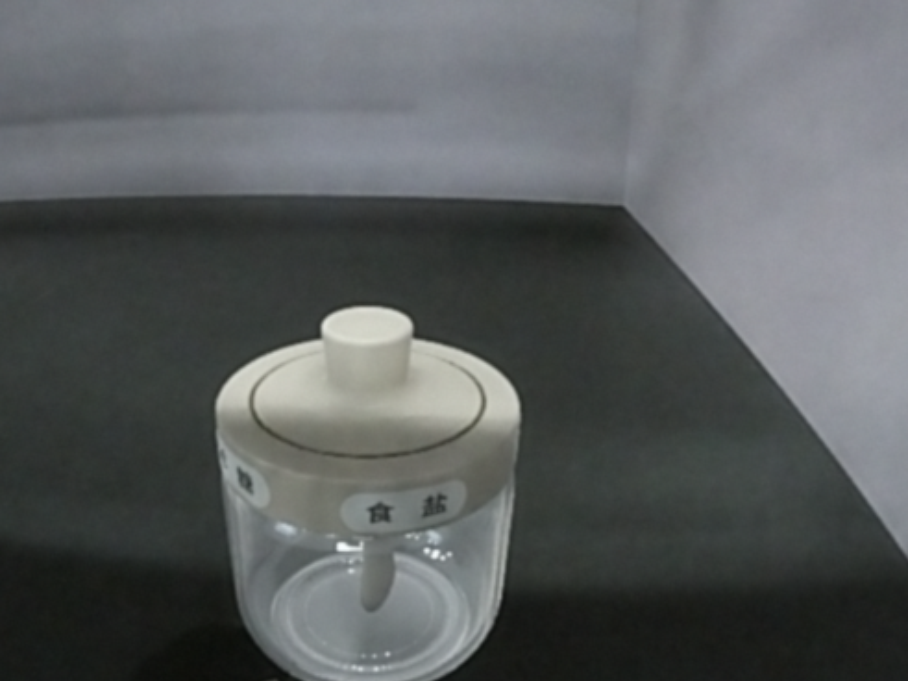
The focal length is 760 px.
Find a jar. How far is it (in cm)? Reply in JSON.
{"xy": [319, 533], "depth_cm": 17.1}
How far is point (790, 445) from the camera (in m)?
0.32
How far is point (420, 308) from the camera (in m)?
0.48
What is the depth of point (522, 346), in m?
0.42
